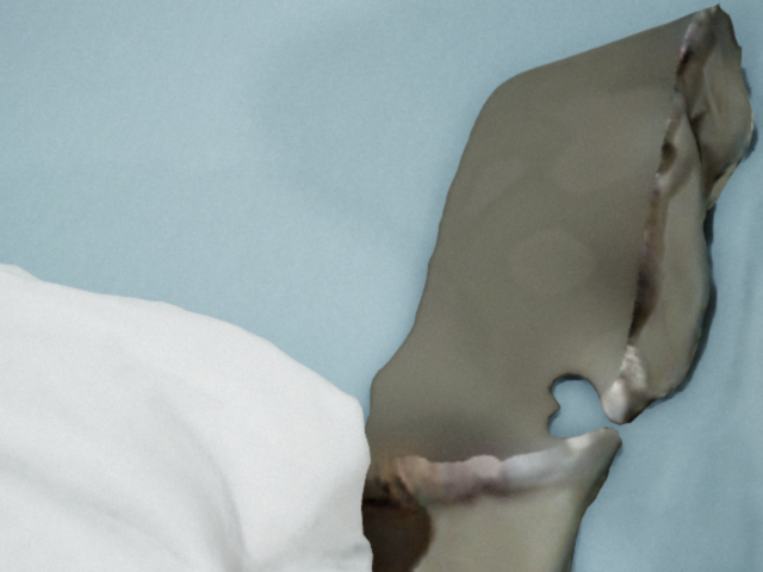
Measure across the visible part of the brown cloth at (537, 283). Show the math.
Physical size ≈ 11.6 cm
Endpoints: (435, 243), (697, 347)
Size in pixels = √((697 - 435)² + (347 - 243)²) = 282 px
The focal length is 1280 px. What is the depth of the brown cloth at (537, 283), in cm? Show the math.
Distance = focal length × physical size / size in pixels = 1280 × 11.6 / 282 = 52.7 cm
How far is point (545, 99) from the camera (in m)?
0.557
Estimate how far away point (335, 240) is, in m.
0.559
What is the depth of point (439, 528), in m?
0.457
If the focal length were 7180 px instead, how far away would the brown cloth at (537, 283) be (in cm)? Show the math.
Distance = focal length × physical size / size in pixels = 7180 × 11.6 / 282 = 295.3 cm
